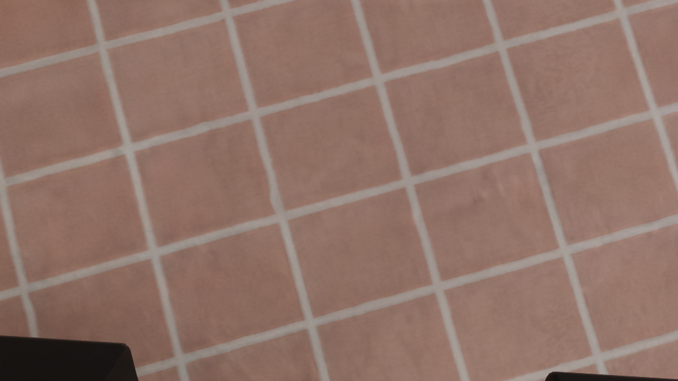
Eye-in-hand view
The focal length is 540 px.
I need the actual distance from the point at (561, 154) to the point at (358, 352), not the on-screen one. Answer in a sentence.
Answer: They're about 103 mm apart.
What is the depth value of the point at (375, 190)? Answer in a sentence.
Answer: It's roughly 197 mm from the lens.
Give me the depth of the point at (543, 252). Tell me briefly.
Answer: Looks like 195 mm.
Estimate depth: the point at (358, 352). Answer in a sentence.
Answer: I'd estimate 192 mm.
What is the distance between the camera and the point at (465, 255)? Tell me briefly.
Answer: 195 mm from the camera.
